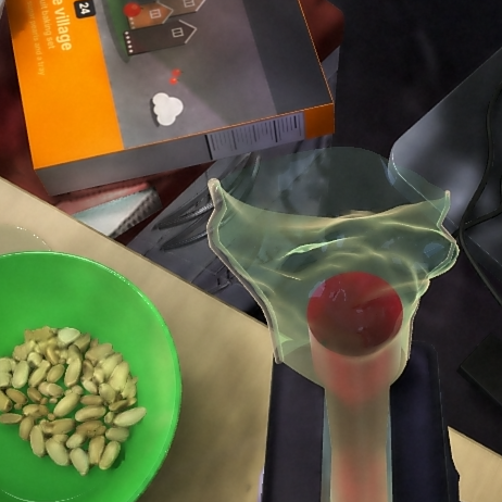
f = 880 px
How big is the gap between the gripper tips and the peanut at pixel column 34, row 413? Answer in cm. Number only.
41.3
